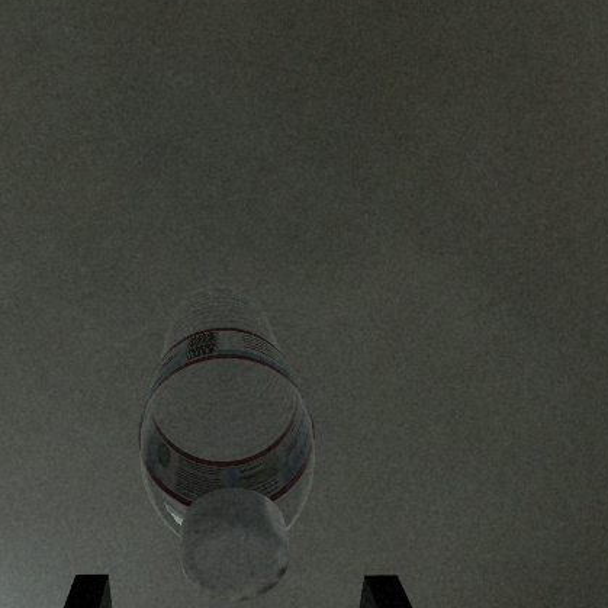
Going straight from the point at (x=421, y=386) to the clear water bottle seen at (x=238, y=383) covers 0.21 m.
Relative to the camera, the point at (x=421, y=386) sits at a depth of 0.33 m.
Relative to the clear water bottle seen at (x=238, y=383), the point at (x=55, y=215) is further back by 0.11 m.
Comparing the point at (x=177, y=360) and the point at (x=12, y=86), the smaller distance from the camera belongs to the point at (x=177, y=360).
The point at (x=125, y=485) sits 0.31 m from the camera.
